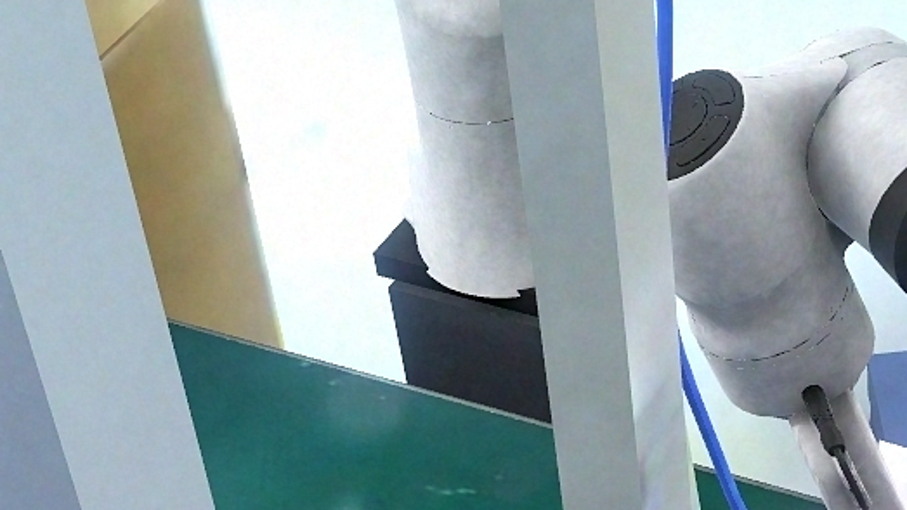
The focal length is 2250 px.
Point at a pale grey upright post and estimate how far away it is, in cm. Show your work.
Location: (599, 363)
Opposite edges: (544, 365), (679, 350)
Span in the image = sqrt((679 - 544)**2 + (365 - 350)**2) = 136 px
True span ~ 6.4 cm
Depth = focal length * true span / span in the image = 2250 * 6.4 / 136 = 105.9 cm
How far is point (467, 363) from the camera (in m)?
1.662
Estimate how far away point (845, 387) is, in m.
1.175
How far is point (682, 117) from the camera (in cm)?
109.9
